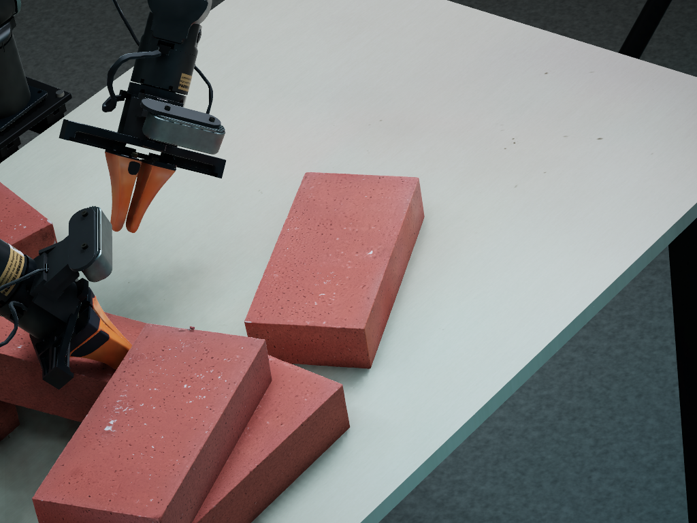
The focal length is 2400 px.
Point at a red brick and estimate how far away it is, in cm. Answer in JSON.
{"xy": [304, 316], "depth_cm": 224.1}
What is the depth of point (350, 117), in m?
2.583
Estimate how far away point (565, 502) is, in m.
3.150
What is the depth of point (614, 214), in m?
2.382
